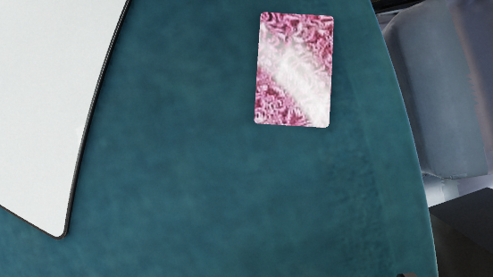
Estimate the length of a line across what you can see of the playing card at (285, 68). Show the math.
Actual span ≈ 5.5 cm
Edges: (257, 67), (331, 71)
Apparent span = sqrt((331 - 257)^2 + (71 - 67)^2) = 74 px
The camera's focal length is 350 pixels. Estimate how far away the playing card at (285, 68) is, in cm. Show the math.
Distance = focal length * actual span / apparent span = 350 * 5.5 / 74 = 26.0 cm
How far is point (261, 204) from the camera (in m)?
0.266
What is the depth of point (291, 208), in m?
0.265
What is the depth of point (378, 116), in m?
0.254
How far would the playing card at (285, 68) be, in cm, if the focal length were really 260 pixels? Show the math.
Distance = focal length * actual span / apparent span = 260 * 5.5 / 74 = 19.3 cm
